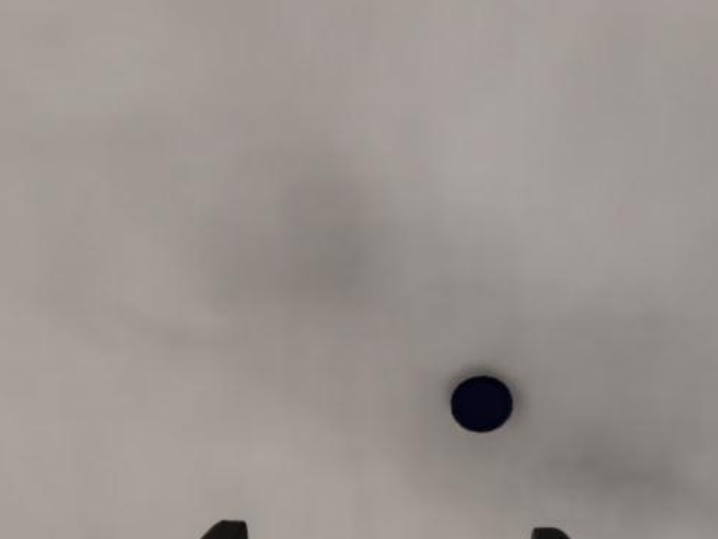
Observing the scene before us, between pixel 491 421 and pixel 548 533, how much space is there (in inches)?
1.88

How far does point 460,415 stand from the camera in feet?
0.499

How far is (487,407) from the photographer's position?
152mm

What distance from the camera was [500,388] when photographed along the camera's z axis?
0.150m

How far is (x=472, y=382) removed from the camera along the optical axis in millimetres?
150

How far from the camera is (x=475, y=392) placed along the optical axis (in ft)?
0.494

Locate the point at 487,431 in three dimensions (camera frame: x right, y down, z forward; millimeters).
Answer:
(19, 24, 153)

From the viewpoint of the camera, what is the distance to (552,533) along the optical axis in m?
0.105

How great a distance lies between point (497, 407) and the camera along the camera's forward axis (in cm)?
15.2

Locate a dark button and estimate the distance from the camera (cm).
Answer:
(488,394), 15.1 cm

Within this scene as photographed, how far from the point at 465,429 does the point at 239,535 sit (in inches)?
2.18

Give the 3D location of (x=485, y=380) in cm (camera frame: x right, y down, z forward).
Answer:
(1.8, 1.6, 15.0)

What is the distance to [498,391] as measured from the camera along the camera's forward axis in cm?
15.0
